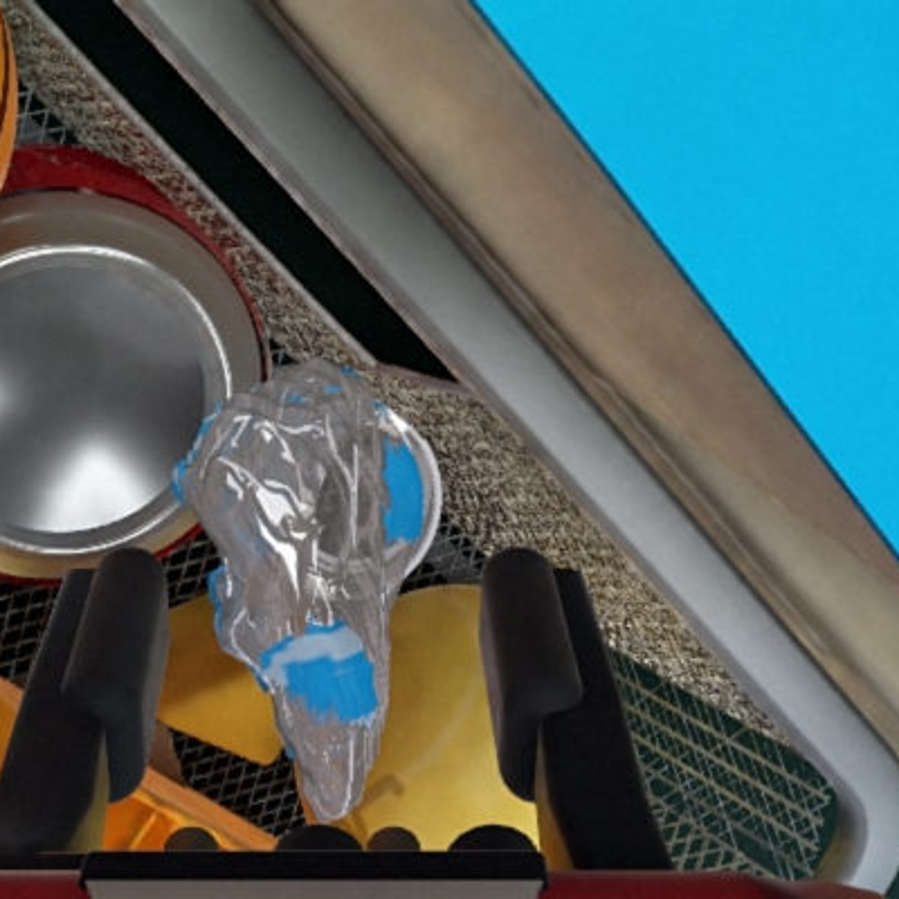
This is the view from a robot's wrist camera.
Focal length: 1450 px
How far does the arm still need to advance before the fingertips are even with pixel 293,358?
6.8 cm
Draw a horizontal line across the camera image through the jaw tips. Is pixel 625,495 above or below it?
above
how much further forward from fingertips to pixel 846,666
2.3 cm
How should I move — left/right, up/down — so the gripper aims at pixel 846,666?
8.2 cm to the right, 2.8 cm down
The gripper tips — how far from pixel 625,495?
4.3 cm
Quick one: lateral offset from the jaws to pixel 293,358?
0.6 cm to the left
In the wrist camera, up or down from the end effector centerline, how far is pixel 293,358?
0.5 cm up
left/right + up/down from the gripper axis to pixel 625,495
4.1 cm to the right, 1.1 cm up
